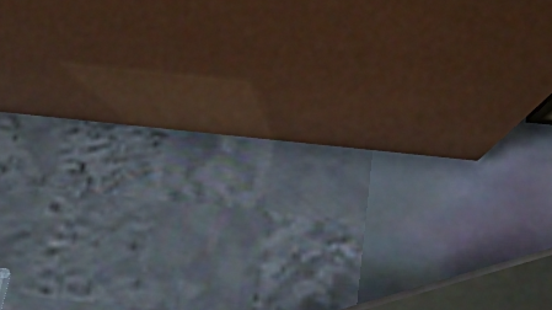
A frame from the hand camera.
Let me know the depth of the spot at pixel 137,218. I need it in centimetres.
16.0 cm.
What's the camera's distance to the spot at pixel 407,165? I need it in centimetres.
I'd say 15.3 cm.
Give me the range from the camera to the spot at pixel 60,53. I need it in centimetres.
12.1 cm from the camera.
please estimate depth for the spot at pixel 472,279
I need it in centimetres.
10.3 cm.
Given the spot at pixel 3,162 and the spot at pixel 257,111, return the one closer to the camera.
Closer: the spot at pixel 257,111
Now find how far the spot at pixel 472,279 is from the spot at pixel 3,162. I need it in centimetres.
Best guess: 15.6 cm.
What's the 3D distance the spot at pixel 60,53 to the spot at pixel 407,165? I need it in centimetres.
Best guess: 10.3 cm.
